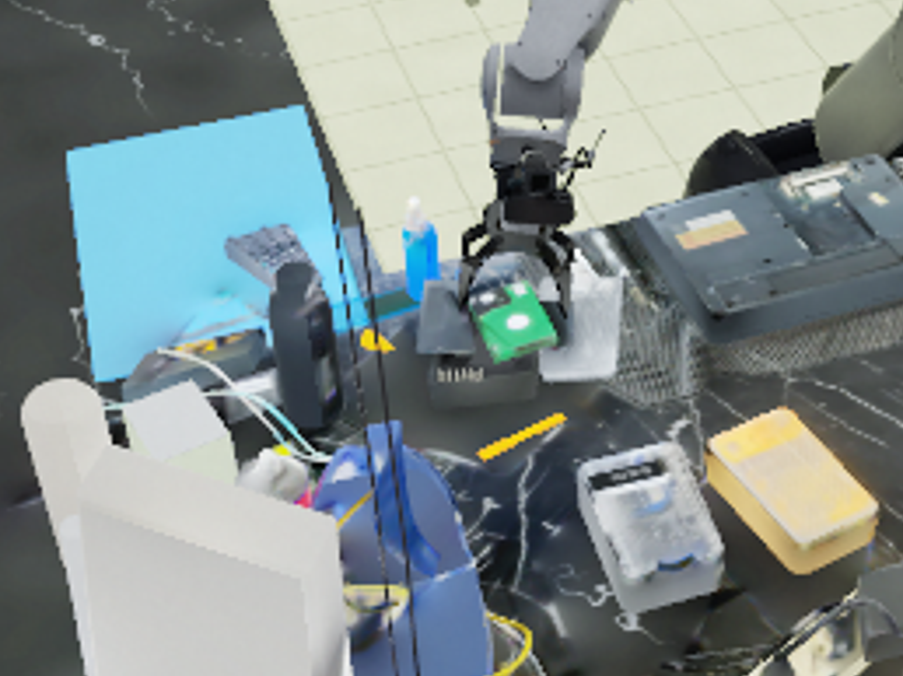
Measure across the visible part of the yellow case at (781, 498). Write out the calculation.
Physical size ~ 10.3 cm
Opposite edges: (752, 525), (829, 455)
Size in pixels = sqrt((829 - 752)**2 + (525 - 455)**2) = 104 px
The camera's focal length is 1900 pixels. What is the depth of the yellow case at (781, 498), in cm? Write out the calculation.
Depth = focal length * physical size / size in pixels = 1900 * 10.3 / 104 = 188.2 cm
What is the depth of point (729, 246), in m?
2.061
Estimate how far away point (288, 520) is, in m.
1.330
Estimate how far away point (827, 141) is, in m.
2.868
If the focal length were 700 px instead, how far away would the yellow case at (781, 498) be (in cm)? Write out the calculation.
Depth = focal length * physical size / size in pixels = 700 * 10.3 / 104 = 69.3 cm
